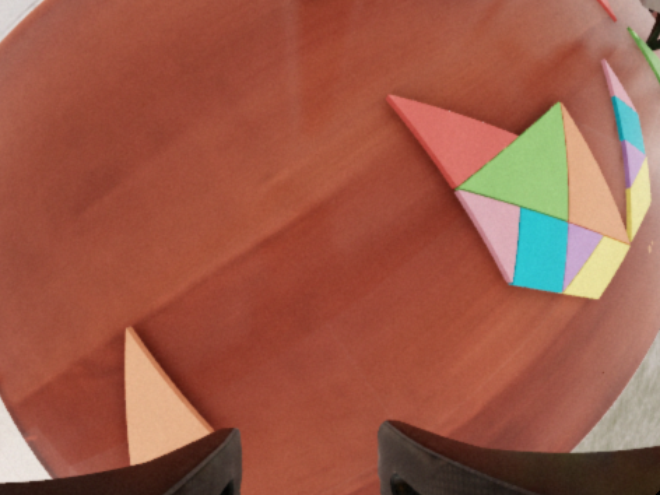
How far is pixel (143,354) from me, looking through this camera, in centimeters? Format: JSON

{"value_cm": 11.5}

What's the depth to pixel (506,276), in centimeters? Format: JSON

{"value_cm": 13.4}

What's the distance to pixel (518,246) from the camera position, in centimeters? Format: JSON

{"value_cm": 13.5}

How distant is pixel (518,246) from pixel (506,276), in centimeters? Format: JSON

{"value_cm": 1.5}

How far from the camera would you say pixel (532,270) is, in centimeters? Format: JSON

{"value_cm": 13.5}

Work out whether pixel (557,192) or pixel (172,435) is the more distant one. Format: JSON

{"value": "pixel (557,192)"}

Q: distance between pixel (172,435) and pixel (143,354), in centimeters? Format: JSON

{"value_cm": 4.2}

